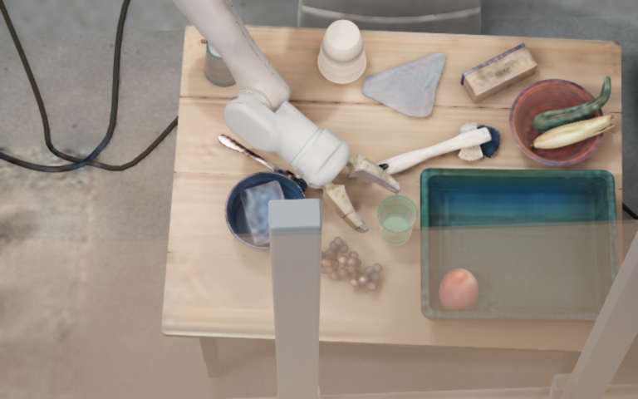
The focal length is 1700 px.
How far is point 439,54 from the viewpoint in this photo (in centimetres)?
307.5

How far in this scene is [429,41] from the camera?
10.146 ft

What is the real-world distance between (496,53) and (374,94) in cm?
23.9

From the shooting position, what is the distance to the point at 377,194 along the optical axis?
2.982 m

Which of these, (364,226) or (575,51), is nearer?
(364,226)

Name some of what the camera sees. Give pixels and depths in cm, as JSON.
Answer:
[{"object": "grey towel", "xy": [414, 79], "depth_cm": 305.4}, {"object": "green cucumber", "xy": [563, 115], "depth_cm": 297.3}, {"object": "eraser", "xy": [504, 66], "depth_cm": 303.1}, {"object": "yellow banana", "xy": [547, 140], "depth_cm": 297.0}, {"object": "white dish brush", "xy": [485, 142], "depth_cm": 298.6}]

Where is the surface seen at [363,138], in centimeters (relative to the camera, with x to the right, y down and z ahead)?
(7.9, -10.9, 302.2)

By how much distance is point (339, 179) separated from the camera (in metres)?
2.993

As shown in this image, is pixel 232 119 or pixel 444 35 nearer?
pixel 232 119

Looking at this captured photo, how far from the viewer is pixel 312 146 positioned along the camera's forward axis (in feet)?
9.382

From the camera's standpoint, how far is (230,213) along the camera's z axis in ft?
9.579

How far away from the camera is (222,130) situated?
3.026m

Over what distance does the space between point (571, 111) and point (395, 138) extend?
1.028 feet

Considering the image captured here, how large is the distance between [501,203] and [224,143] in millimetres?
500

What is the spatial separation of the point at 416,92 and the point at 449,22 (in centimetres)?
43.9

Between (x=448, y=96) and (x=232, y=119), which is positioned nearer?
(x=232, y=119)

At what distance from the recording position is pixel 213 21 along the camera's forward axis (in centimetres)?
278.8

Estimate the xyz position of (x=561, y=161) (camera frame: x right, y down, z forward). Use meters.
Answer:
(0.419, -0.065, 2.940)
